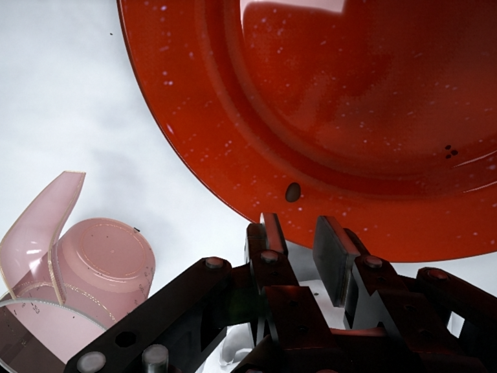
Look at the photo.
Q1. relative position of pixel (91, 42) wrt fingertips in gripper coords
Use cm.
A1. The gripper-frame move from the fingertips to pixel (91, 42) is 10.2 centimetres left, 8.1 centimetres up and 6.4 centimetres forward.

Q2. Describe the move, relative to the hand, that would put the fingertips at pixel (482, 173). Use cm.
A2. The fingertips will meet pixel (482, 173) after a gripper-frame move of 9.9 centimetres right, 1.9 centimetres up and 3.1 centimetres forward.

